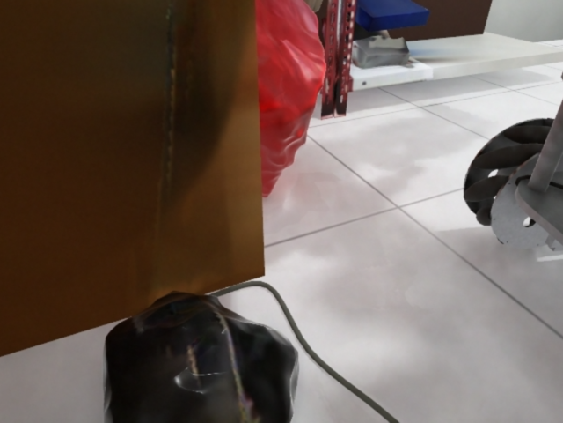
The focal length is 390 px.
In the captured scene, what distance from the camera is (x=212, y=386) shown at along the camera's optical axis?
1.052ft

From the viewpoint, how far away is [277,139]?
0.58 meters

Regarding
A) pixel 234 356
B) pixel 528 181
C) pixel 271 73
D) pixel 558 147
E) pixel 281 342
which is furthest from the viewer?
pixel 271 73

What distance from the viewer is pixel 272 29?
55.2cm

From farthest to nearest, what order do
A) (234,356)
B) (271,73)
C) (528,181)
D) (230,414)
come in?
(271,73) > (528,181) > (234,356) > (230,414)

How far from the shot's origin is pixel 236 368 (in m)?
0.34

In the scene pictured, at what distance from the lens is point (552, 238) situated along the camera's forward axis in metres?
0.49

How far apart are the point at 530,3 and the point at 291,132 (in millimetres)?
1869

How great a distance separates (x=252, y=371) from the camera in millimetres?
343

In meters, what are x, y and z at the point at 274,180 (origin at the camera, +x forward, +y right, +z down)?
(0.689, -0.012, -0.055)

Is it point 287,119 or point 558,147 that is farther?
point 287,119

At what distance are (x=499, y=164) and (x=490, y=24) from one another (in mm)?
1597

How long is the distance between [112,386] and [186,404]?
0.07 m

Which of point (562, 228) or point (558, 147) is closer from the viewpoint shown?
point (562, 228)

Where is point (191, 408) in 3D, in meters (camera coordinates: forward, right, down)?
(0.309, -0.071, 0.154)

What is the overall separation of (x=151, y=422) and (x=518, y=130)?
553mm

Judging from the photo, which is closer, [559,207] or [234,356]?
[234,356]

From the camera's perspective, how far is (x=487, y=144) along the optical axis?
0.56m

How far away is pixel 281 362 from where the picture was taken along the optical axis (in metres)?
0.37

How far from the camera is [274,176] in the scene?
0.68 m

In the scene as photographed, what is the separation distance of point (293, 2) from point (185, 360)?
21.37 inches

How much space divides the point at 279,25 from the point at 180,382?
1.574ft

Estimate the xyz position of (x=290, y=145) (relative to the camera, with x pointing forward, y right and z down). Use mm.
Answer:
(617, 15, -104)
